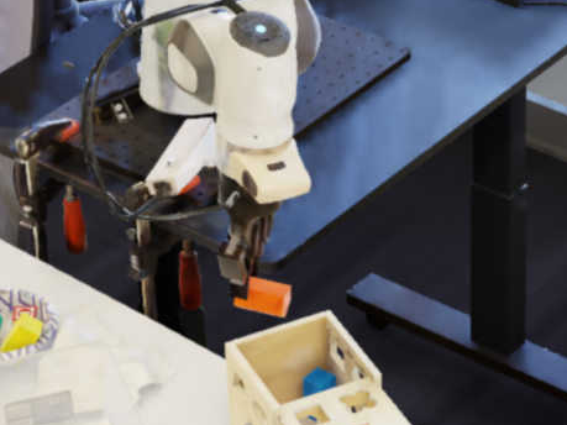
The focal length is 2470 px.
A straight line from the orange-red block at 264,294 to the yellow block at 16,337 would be 0.40 m long.
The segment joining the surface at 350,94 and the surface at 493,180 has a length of 0.72 m.
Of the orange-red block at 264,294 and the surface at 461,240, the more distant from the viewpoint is the surface at 461,240.
